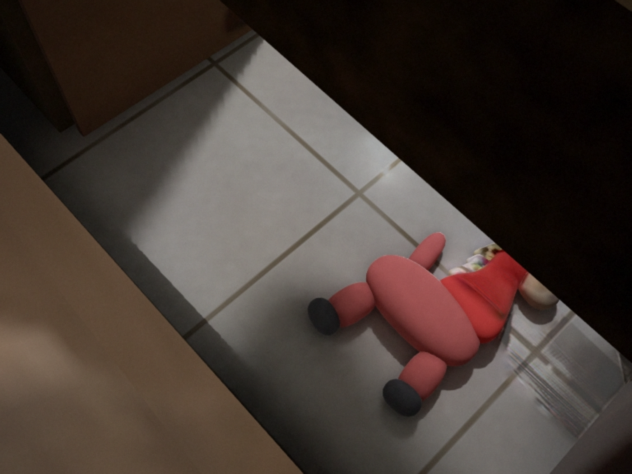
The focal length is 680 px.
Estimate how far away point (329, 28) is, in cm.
49.2
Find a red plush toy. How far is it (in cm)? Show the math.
Position in the image: (449, 309)
Opposite edges: (391, 255), (471, 358)
Span in pixels = sqrt((471 - 391)^2 + (358 - 255)^2) = 130 px
Physical span ≈ 18.8 cm
Depth = focal length * physical span / span in pixels = 680 * 18.8 / 130 = 98.3 cm
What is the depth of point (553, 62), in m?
0.351
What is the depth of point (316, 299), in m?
0.992
